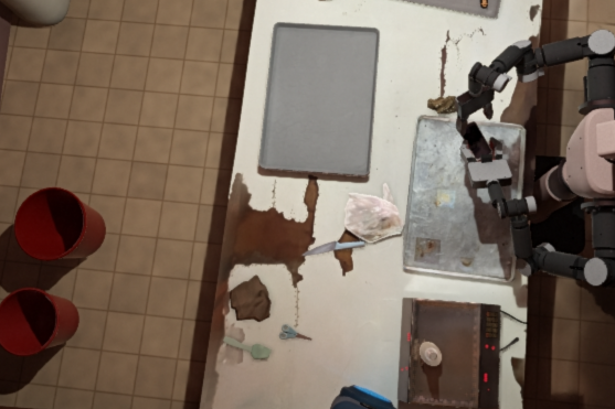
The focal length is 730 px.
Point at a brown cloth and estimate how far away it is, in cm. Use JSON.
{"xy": [257, 300], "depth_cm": 292.2}
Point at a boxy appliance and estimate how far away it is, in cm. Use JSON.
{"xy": [477, 377], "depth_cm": 268.0}
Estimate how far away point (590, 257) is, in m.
3.756
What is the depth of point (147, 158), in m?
4.018
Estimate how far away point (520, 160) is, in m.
3.007
